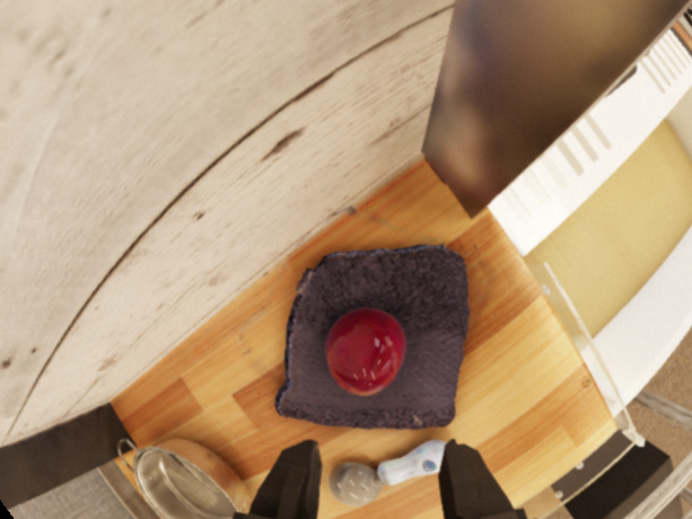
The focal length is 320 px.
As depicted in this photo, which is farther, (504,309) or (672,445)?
(672,445)

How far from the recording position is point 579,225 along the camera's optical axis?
9.85 inches

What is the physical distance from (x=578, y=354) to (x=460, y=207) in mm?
124

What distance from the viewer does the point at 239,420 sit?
190 mm

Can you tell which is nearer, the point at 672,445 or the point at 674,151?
the point at 674,151

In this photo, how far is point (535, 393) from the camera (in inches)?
6.38

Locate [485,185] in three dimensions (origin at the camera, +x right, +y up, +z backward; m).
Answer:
(0.059, 0.031, -0.123)

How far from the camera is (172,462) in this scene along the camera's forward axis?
0.200 m

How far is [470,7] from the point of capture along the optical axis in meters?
0.056

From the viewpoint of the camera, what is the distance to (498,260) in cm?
16.7

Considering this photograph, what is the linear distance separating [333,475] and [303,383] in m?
0.067

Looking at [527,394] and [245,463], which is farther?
[245,463]

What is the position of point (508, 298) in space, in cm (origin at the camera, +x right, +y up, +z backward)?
(9.3, -2.4, -16.6)

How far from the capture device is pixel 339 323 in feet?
0.505

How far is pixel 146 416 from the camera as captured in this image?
0.204m

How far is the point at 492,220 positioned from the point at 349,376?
0.116m
